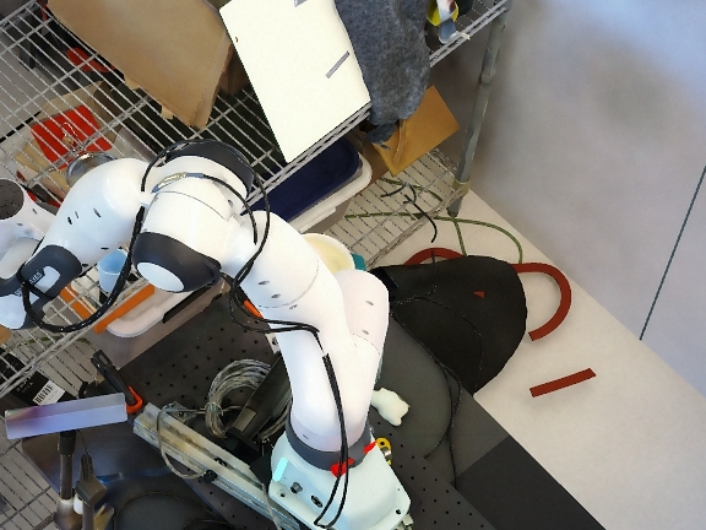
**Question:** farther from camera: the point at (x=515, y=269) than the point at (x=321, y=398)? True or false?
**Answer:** True

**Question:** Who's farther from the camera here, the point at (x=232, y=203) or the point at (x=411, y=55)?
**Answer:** point at (x=411, y=55)

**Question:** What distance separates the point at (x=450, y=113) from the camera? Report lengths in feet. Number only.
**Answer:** 17.3

